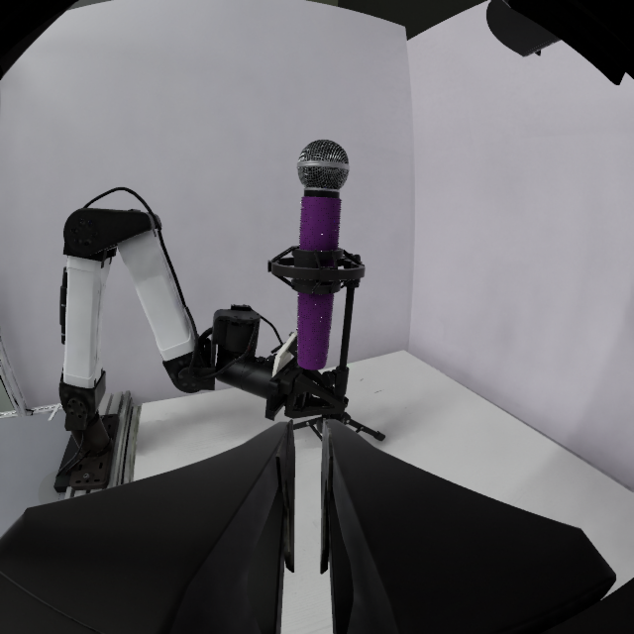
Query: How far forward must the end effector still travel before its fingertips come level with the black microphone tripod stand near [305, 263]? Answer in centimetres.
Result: I'd say 21.9 centimetres.
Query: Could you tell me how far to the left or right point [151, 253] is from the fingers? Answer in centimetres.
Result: I'd say 21.4 centimetres to the left.
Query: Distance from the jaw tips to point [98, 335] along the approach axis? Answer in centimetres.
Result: About 29.4 centimetres, forward only.
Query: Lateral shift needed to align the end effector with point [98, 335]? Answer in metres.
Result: Best guess: 0.320 metres to the left.
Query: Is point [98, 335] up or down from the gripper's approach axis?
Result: In the gripper frame, the vertical direction toward point [98, 335] is down.
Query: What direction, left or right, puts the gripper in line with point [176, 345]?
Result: Hmm, left.
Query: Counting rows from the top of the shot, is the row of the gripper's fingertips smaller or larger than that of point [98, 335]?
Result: The row number is larger for the gripper's fingertips.
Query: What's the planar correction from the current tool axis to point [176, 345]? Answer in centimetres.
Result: It's 19.3 centimetres to the left and 7.2 centimetres down in the gripper's frame.
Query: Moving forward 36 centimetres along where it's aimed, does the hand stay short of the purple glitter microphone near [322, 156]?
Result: no
